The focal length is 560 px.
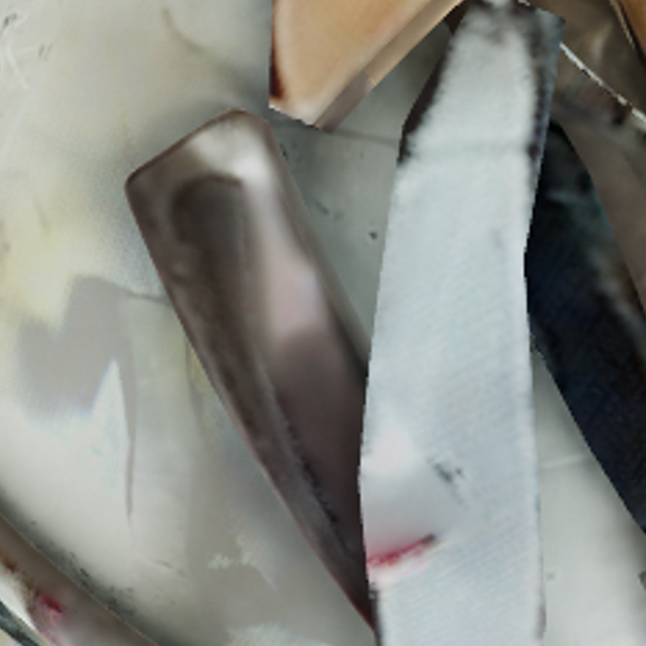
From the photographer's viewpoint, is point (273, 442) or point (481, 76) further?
point (273, 442)

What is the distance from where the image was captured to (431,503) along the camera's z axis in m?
0.10

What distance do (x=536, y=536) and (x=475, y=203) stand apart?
65mm

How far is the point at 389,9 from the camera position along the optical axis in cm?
9.2

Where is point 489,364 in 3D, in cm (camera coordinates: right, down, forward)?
(2.9, 0.7, 9.6)

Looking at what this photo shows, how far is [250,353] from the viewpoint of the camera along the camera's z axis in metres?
0.11

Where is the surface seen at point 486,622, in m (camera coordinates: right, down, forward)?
(0.032, 0.064, 0.105)

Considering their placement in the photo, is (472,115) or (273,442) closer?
(472,115)

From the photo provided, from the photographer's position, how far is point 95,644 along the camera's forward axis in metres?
0.14

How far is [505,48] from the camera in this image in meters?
0.09

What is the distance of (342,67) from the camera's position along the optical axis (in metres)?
0.10

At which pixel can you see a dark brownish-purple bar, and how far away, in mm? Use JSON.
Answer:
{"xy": [309, 381], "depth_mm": 105}

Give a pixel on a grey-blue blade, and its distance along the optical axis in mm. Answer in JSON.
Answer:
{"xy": [481, 544], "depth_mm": 102}

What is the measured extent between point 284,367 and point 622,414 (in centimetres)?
7.0

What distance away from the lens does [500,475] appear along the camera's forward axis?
99mm

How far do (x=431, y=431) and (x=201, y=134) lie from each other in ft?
0.23

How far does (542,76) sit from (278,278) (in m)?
0.06

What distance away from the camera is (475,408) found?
9.8cm
